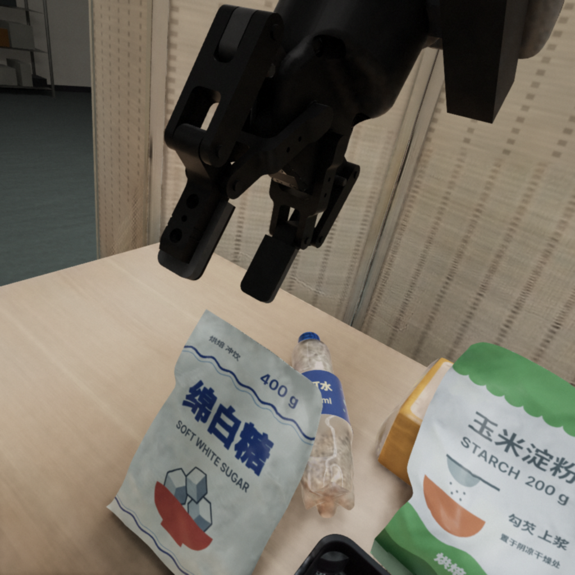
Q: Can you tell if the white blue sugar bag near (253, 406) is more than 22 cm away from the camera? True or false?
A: True
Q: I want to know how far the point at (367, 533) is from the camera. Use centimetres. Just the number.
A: 36.3
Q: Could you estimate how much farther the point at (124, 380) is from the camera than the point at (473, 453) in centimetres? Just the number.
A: 13.0
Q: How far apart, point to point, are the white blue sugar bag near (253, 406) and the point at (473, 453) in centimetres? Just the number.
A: 18.8
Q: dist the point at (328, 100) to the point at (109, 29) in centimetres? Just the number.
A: 88.8
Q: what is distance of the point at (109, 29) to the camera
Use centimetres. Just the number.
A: 85.8
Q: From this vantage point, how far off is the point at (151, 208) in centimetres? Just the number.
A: 79.5
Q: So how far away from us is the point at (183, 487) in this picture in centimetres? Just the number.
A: 29.5
